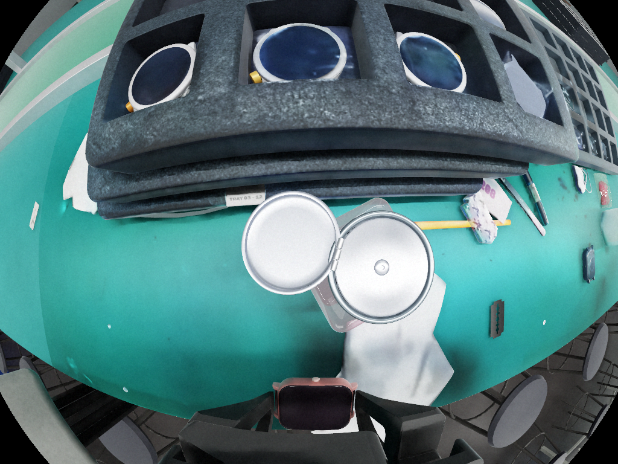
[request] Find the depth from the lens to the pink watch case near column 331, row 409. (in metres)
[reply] 0.120 m
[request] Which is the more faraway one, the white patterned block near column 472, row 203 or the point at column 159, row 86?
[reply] the white patterned block near column 472, row 203
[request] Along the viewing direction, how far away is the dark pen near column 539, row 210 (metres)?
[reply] 0.200 m
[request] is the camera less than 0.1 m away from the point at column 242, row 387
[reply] no
